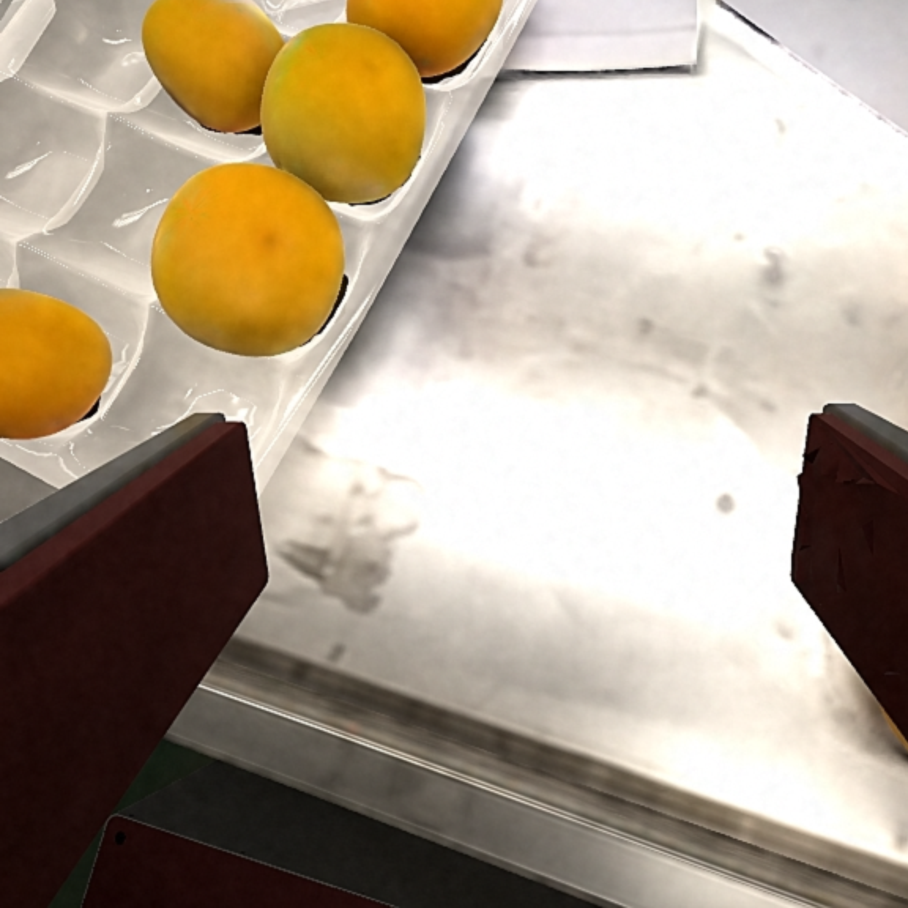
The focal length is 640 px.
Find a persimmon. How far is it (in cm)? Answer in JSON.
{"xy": [271, 248], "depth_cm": 16.4}
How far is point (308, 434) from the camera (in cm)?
19.8
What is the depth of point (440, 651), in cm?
17.8
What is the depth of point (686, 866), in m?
0.14
